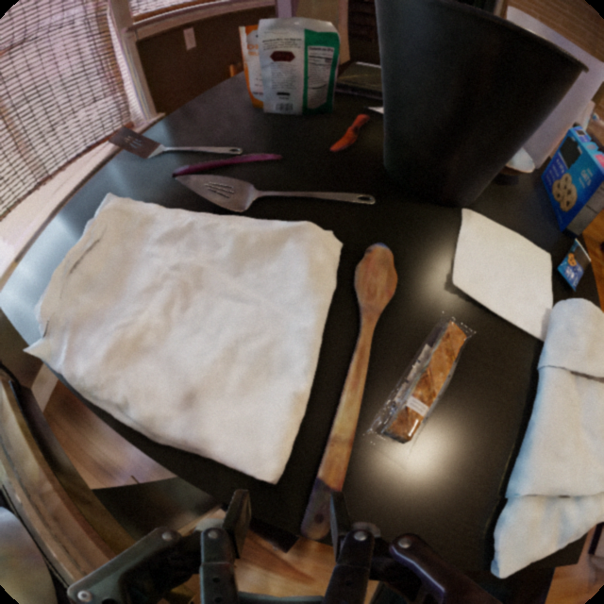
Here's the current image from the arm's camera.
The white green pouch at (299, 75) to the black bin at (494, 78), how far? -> 37.1 centimeters
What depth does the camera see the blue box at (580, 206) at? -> 29.7 centimeters
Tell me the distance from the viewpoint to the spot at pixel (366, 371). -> 24.6 centimeters
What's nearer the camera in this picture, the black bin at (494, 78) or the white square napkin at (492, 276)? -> the black bin
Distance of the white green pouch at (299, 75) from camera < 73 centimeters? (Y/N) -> Y
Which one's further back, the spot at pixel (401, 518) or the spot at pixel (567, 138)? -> the spot at pixel (567, 138)
